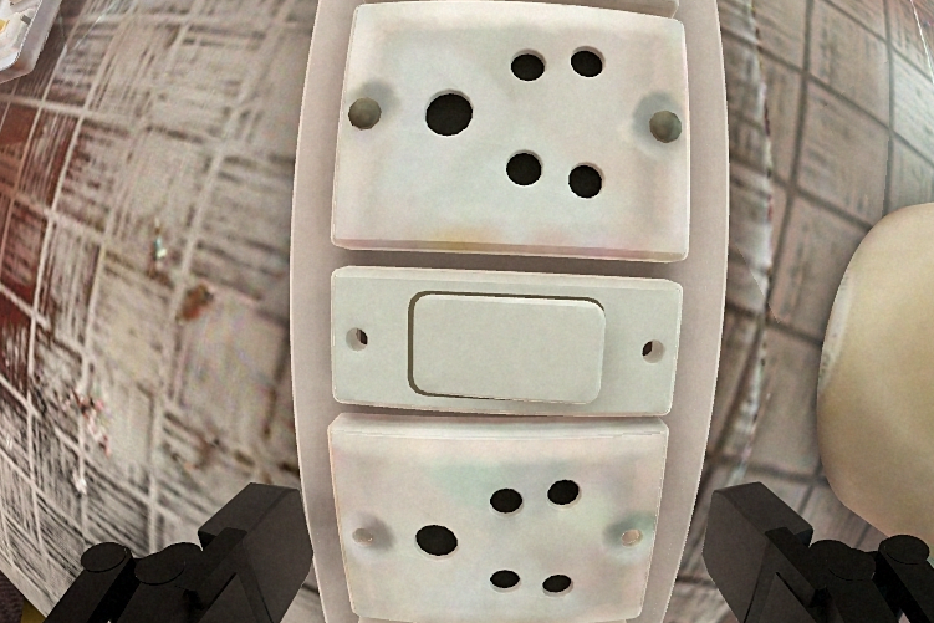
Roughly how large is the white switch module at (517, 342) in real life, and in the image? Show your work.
Physical size ≈ 5.6 cm
Edge pixels: (330, 335), (677, 349)
Apparent size = sqrt((677 - 330)^2 + (349 - 335)^2) = 347 px
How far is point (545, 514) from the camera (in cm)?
7.0
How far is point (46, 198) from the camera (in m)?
0.092
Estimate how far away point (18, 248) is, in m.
0.092
